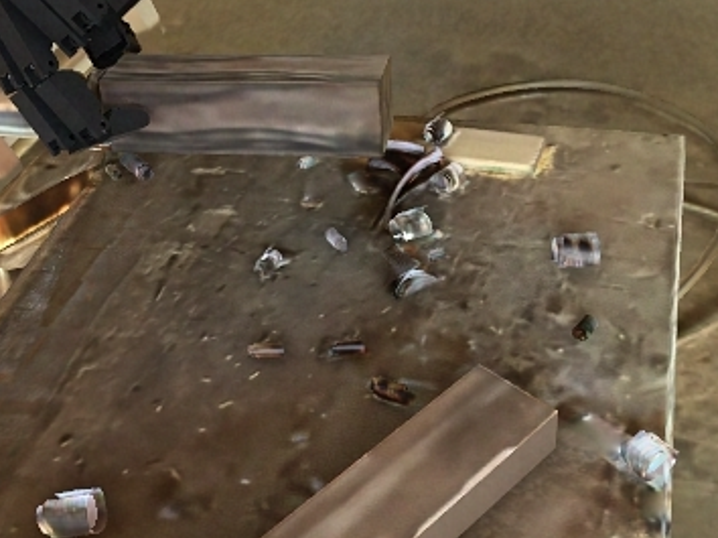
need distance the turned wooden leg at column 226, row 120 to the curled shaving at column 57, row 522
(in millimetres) I get 315 millimeters.
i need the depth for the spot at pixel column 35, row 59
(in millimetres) That's 719 millimeters.
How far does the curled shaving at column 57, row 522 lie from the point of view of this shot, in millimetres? Maybe 591 millimeters.
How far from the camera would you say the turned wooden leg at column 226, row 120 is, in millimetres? 772 millimeters, roughly.
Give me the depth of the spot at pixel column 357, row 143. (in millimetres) That's 764 millimeters.
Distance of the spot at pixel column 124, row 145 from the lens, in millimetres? About 796 millimeters from the camera.
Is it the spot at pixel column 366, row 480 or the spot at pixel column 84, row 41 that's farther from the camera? Farther: the spot at pixel column 84, row 41
